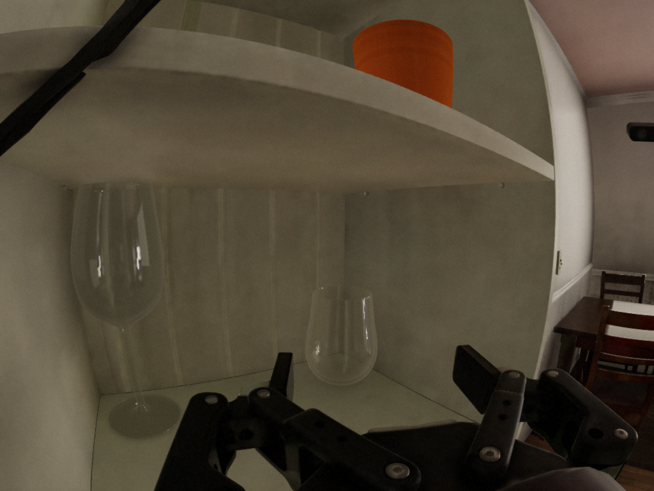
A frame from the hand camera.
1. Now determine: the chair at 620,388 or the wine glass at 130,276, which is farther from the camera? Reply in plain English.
As for the chair at 620,388 and the wine glass at 130,276, the farther away is the chair.
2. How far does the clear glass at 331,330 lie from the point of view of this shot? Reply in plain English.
The z-distance from the camera to the clear glass at 331,330 is 13.0 inches.
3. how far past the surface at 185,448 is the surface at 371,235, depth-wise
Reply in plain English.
Subtracting the depth of the surface at 185,448 from that of the surface at 371,235 gives 12.7 inches.
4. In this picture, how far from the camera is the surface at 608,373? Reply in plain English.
Seen from the camera, the surface at 608,373 lies at a depth of 37.4 inches.
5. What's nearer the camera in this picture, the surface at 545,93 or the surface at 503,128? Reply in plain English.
Out of the surface at 545,93 and the surface at 503,128, closest to the camera is the surface at 545,93.
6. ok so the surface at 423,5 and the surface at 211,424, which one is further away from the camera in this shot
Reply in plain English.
Comparing how far the surface at 423,5 and the surface at 211,424 are from the camera, the farther is the surface at 423,5.
